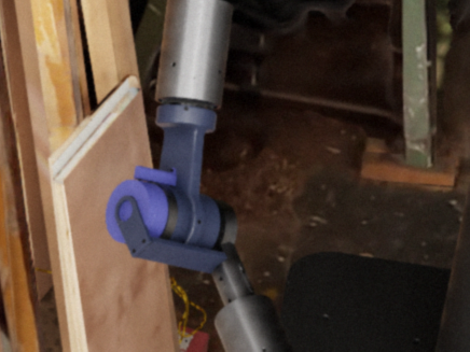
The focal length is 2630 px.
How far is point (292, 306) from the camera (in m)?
3.656
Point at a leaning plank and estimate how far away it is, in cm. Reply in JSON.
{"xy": [18, 257], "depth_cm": 359.0}
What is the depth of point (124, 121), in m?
3.469
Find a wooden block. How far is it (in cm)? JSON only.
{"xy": [445, 176], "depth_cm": 461.8}
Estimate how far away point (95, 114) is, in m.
3.442
